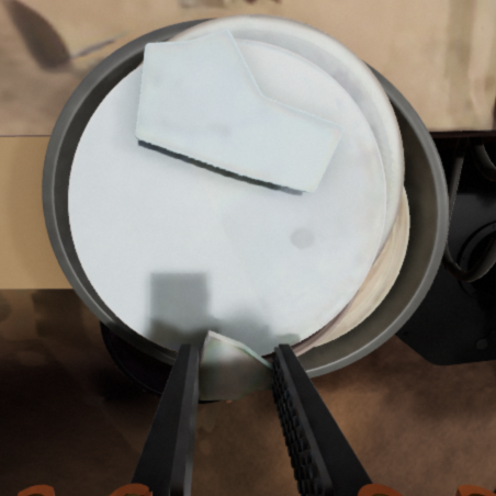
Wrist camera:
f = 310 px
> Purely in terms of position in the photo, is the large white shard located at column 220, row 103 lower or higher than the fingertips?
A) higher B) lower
A
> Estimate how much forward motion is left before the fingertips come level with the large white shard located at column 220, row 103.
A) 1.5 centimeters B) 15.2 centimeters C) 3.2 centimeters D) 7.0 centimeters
A
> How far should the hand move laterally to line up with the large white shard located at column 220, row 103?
Left 0.6 centimeters
